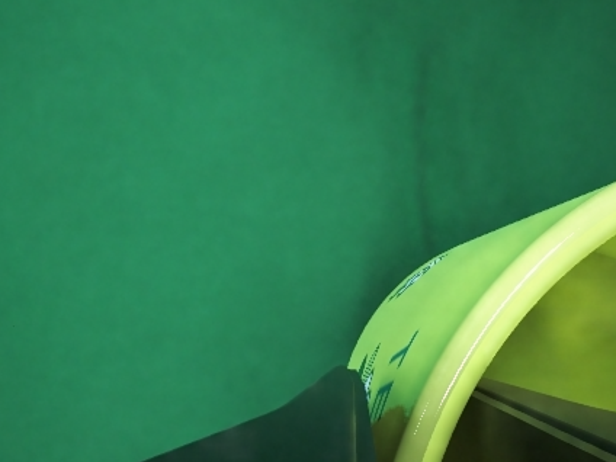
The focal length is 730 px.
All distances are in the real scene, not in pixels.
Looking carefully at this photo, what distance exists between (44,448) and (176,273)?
54 mm

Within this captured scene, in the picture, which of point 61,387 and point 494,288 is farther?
point 61,387

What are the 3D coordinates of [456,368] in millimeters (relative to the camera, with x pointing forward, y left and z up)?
(60, -12, -11)

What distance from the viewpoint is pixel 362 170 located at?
17.2 centimetres

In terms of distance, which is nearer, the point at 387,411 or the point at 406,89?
the point at 387,411

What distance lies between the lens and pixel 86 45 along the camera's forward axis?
7.07 inches

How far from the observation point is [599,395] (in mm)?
149

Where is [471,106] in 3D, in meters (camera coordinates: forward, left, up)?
(0.168, -0.038, 0.029)

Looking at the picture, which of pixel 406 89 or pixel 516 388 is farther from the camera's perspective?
pixel 406 89

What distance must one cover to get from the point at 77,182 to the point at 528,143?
10.9 cm

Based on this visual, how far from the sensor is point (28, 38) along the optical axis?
0.18 m

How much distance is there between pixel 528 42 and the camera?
16.9 centimetres

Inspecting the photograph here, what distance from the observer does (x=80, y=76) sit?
0.18 meters

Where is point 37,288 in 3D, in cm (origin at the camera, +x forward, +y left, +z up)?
(18.3, 6.7, -1.4)

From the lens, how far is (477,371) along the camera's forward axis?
0.06 metres

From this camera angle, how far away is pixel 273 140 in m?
0.17

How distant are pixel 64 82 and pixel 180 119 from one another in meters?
0.03

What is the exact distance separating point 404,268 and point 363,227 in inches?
0.53

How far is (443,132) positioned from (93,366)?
10.1 cm

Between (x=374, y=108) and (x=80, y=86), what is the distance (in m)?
0.07

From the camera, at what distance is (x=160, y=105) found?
179 mm
